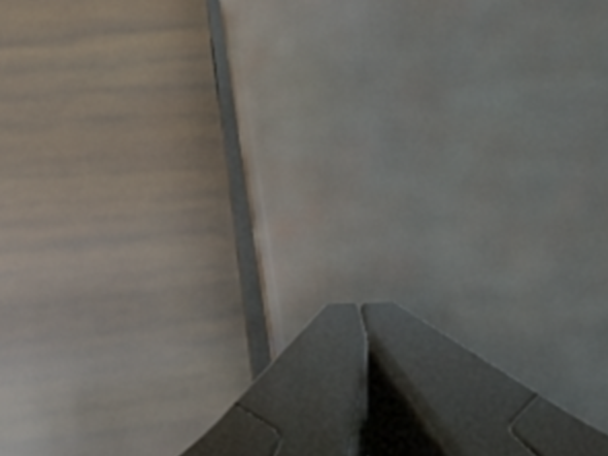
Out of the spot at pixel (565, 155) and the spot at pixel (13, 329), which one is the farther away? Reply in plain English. Ranking the spot at pixel (565, 155) and the spot at pixel (13, 329) by depth, the farther comes out as the spot at pixel (13, 329).
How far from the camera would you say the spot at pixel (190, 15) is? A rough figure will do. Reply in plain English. The depth of the spot at pixel (190, 15) is 19 cm.
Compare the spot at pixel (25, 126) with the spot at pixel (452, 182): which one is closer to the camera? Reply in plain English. Measured from the camera, the closer of the spot at pixel (25, 126) and the spot at pixel (452, 182) is the spot at pixel (452, 182).
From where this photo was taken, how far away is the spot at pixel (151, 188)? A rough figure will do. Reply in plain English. The z-distance from the camera to the spot at pixel (151, 188) is 18 cm.
